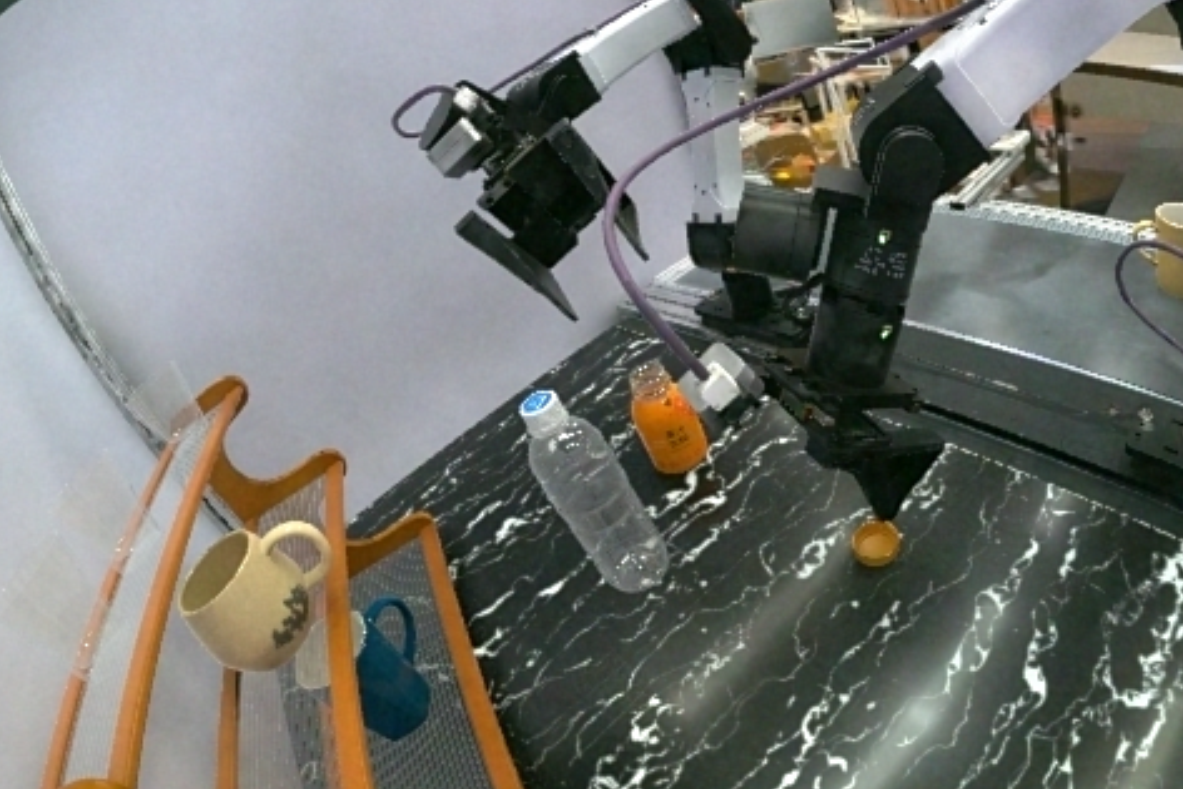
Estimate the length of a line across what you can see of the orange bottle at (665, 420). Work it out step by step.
True size ≈ 12.3 cm
Opposite edges: (640, 366), (689, 470)
Size in the image = sqrt((689 - 640)^2 + (470 - 366)^2) = 115 px
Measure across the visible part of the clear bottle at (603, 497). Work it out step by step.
True size ≈ 5.8 cm
Opposite edges: (566, 520), (628, 483)
Size in the image = sqrt((628 - 566)^2 + (520 - 483)^2) = 72 px
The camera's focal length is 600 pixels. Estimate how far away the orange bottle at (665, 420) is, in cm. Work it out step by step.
Depth = focal length * true size / size in the image = 600 * 12.3 / 115 = 64.2 cm
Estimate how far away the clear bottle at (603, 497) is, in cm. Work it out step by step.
Depth = focal length * true size / size in the image = 600 * 5.8 / 72 = 48.3 cm
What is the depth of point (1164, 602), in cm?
31.8
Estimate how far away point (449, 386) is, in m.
0.916
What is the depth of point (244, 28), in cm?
55.8
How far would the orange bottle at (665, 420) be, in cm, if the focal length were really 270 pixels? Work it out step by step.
Depth = focal length * true size / size in the image = 270 * 12.3 / 115 = 28.9 cm
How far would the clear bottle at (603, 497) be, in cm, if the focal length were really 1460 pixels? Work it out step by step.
Depth = focal length * true size / size in the image = 1460 * 5.8 / 72 = 117.6 cm
